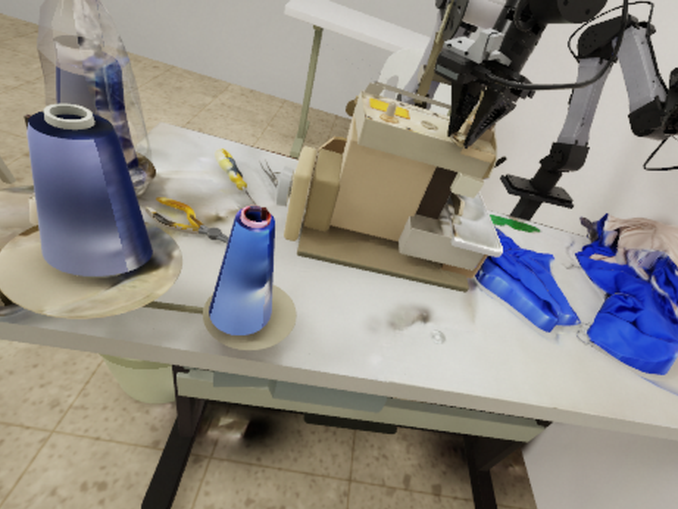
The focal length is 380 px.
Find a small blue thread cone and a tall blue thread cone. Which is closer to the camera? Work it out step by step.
Small blue thread cone: pixel (246, 272), depth ≈ 36.2 cm
Tall blue thread cone: pixel (84, 184), depth ≈ 29.2 cm
Compare the depths: 29.2 < 36.2
Closer: tall blue thread cone
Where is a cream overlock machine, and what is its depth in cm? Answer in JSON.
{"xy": [393, 153], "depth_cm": 53.8}
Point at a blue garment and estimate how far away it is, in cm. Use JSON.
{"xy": [649, 327], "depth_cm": 67.3}
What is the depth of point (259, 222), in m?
0.343
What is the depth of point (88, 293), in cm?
34.7
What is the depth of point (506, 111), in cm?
49.6
